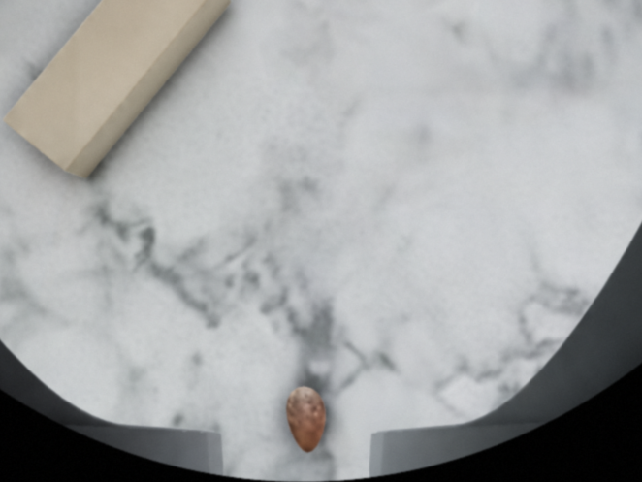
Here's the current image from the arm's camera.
Checking: how far is the point at (541,396) from my camera right now?
=> 4 centimetres.
From the almond at (302,399), how far is the wooden block at (109,80)?
=> roughly 11 centimetres
Find the depth of the almond at (302,399).
=> The camera is 15 centimetres from the almond at (302,399).
depth of the wooden block at (109,80)
=> The wooden block at (109,80) sits about 15 centimetres away.
the depth at the point at (43,384)?
=> 4 centimetres, roughly.
What distance separates the point at (249,314) from the camera?
=> About 16 centimetres.
Where along the depth axis is the point at (268,241), counting from the camera?
=> Close to 16 centimetres.
